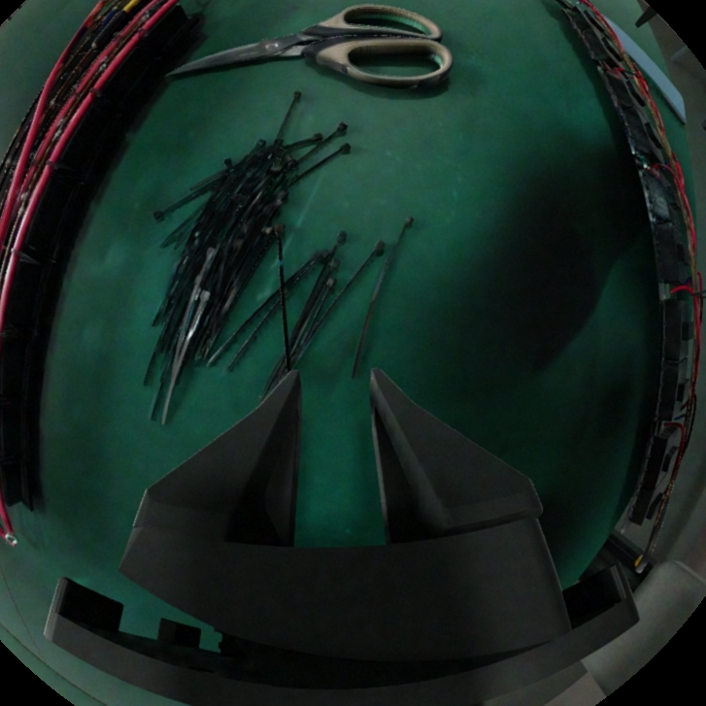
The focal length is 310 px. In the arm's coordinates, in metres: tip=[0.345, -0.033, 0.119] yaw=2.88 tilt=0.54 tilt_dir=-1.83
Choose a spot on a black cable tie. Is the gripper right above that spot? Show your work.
Black cable tie: at (279, 231)
Going straight down, the gripper lands at: (335, 369)
Offset right in the picture: about -0.025 m
Offset up in the picture: about 0.067 m
Picture right, in the arm's axes = (cos(yaw), sin(yaw)) = (cos(2.88), sin(2.88)) = (-0.966, 0.259)
Picture up, in the arm's axes = (-sin(yaw), cos(yaw)) = (-0.259, -0.966)
Move = offset right * picture right + offset up * picture up = -0.025 * (-0.966, 0.259) + 0.067 * (-0.259, -0.966) = (0.007, -0.071) m
Goal = tip + move = (0.345, -0.033) + (0.007, -0.071) = (0.352, -0.104) m
Length of the move = sqrt(0.007^2 + (-0.071)^2) = 0.071 m
Lined up (within 0.02 m)? 0.071 >= 0.02, so no
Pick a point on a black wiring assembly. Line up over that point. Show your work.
Black wiring assembly: at (672, 333)
Going straight down, the gripper lands at: (335, 369)
Offset right in the picture: about 0.236 m
Offset up in the picture: about 0.011 m
Picture right, in the arm's axes = (cos(yaw), sin(yaw)) = (cos(2.88), sin(2.88)) = (-0.966, 0.259)
Picture up, in the arm's axes = (-sin(yaw), cos(yaw)) = (-0.259, -0.966)
Move = offset right * picture right + offset up * picture up = 0.236 * (-0.966, 0.259) + 0.011 * (-0.259, -0.966) = (-0.231, 0.050) m
Goal = tip + move = (0.345, -0.033) + (-0.231, 0.050) = (0.114, 0.017) m
Length of the move = sqrt((-0.231)^2 + 0.050^2) = 0.236 m
Already lined up (within 0.02 m)? 0.236 >= 0.02, so no
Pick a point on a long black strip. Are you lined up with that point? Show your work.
Long black strip: at (45, 201)
Going straight down, the gripper lands at: (335, 369)
Offset right in the picture: about -0.168 m
Offset up in the picture: about 0.101 m
Picture right, in the arm's axes = (cos(yaw), sin(yaw)) = (cos(2.88), sin(2.88)) = (-0.966, 0.259)
Picture up, in the arm's axes = (-sin(yaw), cos(yaw)) = (-0.259, -0.966)
Move = offset right * picture right + offset up * picture up = -0.168 * (-0.966, 0.259) + 0.101 * (-0.259, -0.966) = (0.136, -0.141) m
Goal = tip + move = (0.345, -0.033) + (0.136, -0.141) = (0.481, -0.174) m
Length of the move = sqrt(0.136^2 + (-0.141)^2) = 0.196 m
Lined up (within 0.02 m)? 0.196 >= 0.02, so no
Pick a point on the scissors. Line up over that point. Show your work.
Scissors: at (325, 50)
Going straight down, the gripper lands at: (335, 369)
Offset right in the picture: about 0.000 m
Offset up in the picture: about 0.187 m
Picture right, in the arm's axes = (cos(yaw), sin(yaw)) = (cos(2.88), sin(2.88)) = (-0.966, 0.259)
Picture up, in the arm's axes = (-sin(yaw), cos(yaw)) = (-0.259, -0.966)
Move = offset right * picture right + offset up * picture up = 0.000 * (-0.966, 0.259) + 0.187 * (-0.259, -0.966) = (-0.048, -0.181) m
Goal = tip + move = (0.345, -0.033) + (-0.048, -0.181) = (0.297, -0.214) m
Length of the move = sqrt((-0.048)^2 + (-0.181)^2) = 0.187 m
Already lined up (within 0.02 m)? 0.187 >= 0.02, so no
